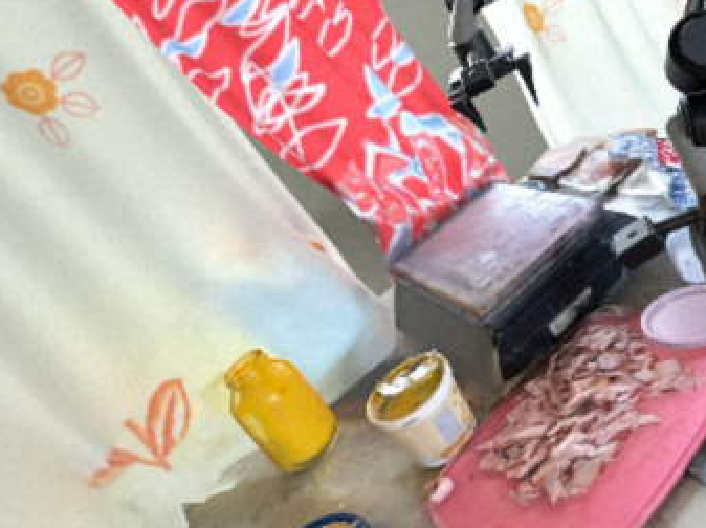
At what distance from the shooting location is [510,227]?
3.162ft

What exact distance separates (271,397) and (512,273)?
0.360 meters

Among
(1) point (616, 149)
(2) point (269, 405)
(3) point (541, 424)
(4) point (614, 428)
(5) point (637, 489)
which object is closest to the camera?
(5) point (637, 489)

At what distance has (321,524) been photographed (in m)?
0.862

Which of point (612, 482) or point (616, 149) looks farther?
point (616, 149)

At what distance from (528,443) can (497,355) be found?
129mm

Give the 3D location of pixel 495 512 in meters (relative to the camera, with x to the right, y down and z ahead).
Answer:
(0.150, 0.253, 0.713)

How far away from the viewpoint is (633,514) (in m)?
0.605

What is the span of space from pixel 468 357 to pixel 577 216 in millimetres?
236

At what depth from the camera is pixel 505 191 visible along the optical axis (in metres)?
1.075

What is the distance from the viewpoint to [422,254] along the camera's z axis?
1068 mm

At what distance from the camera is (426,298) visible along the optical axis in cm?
100.9

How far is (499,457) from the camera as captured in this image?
757 millimetres

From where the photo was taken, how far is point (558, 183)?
1.224 meters

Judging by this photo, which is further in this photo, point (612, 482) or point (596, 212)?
point (596, 212)

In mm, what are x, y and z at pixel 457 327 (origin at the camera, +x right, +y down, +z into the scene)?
(145, 86, 918)

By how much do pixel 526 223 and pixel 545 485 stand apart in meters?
0.382
